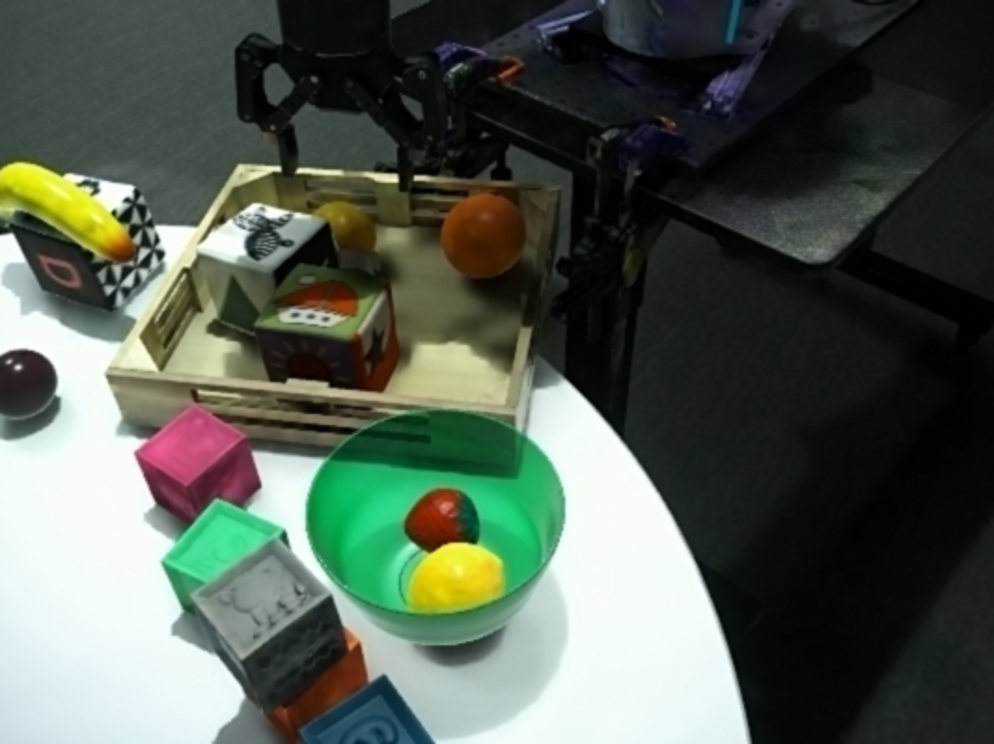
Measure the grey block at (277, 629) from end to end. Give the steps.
Actual span ~ 7.5 cm
Edges: (229, 567), (315, 678)
Span in pixels = sqrt((315 - 229)**2 + (678 - 567)**2) = 140 px
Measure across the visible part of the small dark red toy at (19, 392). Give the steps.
Actual span ~ 5.2 cm
Edges: (19, 349), (19, 419)
Span in pixels = 419 - 349 = 70 px
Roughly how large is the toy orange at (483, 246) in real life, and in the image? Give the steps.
Actual span ~ 7.0 cm
Edges: (483, 193), (483, 277)
Span in pixels = 277 - 193 = 84 px
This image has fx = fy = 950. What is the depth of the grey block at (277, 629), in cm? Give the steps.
Distance from the camera = focal length * actual span / span in pixels = 950 * 7.5 / 140 = 50.9 cm
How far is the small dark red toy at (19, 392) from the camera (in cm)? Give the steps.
Distance from the camera = focal length * actual span / span in pixels = 950 * 5.2 / 70 = 70.6 cm
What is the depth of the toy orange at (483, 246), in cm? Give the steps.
Distance from the camera = focal length * actual span / span in pixels = 950 * 7.0 / 84 = 79.2 cm
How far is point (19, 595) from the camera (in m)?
0.62
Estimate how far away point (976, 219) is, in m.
2.11
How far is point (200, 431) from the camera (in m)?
0.65
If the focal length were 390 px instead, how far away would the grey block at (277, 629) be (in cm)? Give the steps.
Distance from the camera = focal length * actual span / span in pixels = 390 * 7.5 / 140 = 20.9 cm
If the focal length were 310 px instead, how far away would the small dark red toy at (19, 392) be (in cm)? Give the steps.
Distance from the camera = focal length * actual span / span in pixels = 310 * 5.2 / 70 = 23.0 cm
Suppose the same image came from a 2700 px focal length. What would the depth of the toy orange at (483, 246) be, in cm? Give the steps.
Distance from the camera = focal length * actual span / span in pixels = 2700 * 7.0 / 84 = 225.0 cm
